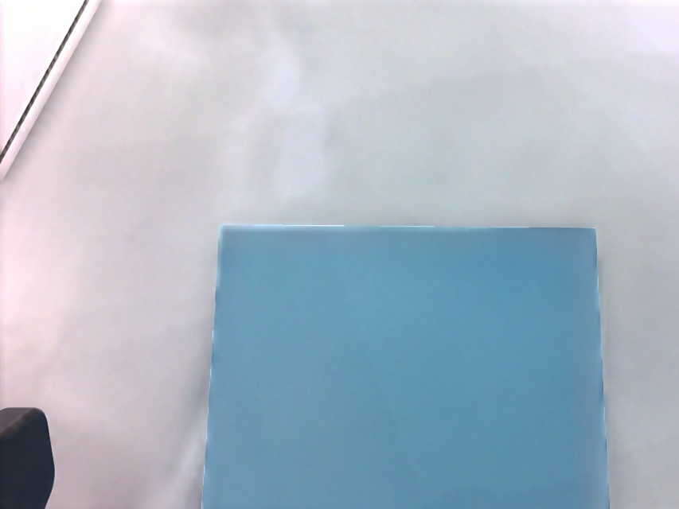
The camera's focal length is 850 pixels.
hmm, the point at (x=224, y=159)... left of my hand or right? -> Left.
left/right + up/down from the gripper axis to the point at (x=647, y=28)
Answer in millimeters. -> Right 59 millimeters and up 40 millimeters.
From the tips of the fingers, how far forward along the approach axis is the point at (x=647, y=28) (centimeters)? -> About 12.3 centimeters.
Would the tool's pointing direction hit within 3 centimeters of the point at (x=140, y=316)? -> Nope.
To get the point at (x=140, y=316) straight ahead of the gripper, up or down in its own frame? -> Down.
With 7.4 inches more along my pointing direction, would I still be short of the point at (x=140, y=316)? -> Nope.
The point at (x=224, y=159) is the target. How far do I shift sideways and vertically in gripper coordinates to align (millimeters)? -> Left 41 millimeters and up 11 millimeters.
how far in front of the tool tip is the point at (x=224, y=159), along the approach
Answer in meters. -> About 0.105 meters.
